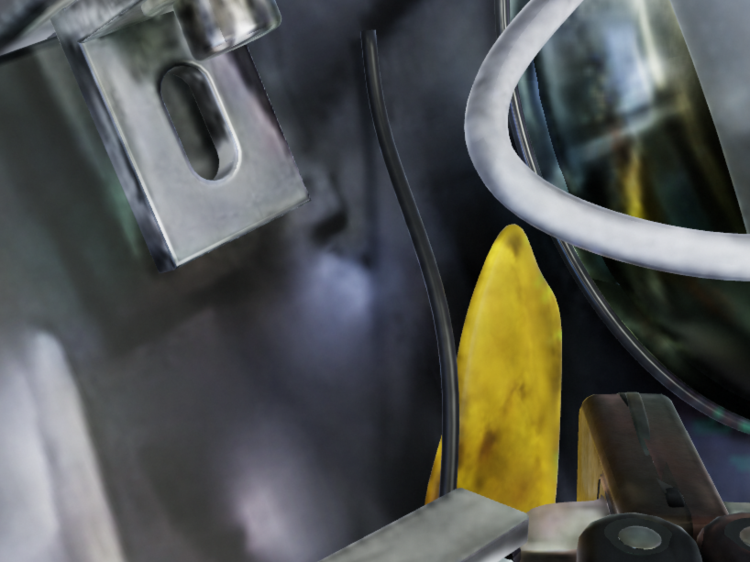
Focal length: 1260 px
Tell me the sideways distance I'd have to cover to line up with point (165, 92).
6.3cm to the left
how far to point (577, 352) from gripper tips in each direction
0.1cm to the left, 0.1cm up, 4.0cm forward
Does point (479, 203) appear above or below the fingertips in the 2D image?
above
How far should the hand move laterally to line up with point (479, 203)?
1.8cm to the left
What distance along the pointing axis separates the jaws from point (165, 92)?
1.7cm
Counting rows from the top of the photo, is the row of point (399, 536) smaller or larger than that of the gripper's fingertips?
larger
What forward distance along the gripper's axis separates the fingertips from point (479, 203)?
3.9cm
